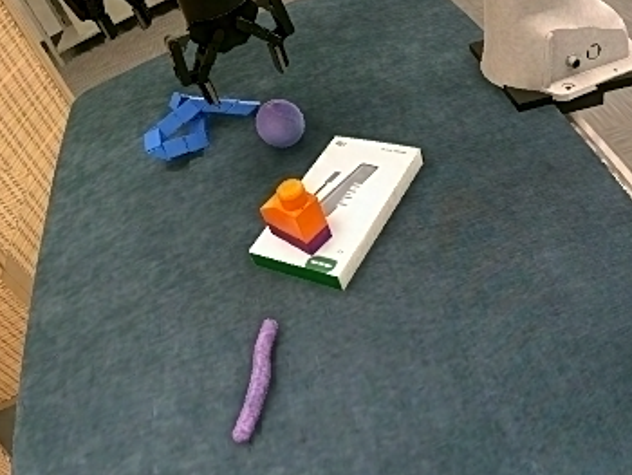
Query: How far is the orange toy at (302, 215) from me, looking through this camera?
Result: 21.7 inches
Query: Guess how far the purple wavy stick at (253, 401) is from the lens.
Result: 19.6 inches
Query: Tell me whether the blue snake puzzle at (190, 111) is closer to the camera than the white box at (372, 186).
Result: No
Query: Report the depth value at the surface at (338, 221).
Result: 24.0 inches
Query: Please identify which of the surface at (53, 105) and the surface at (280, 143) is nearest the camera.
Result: The surface at (280, 143)
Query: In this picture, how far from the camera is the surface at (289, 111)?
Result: 28.5 inches
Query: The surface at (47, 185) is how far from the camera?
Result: 55.9 inches
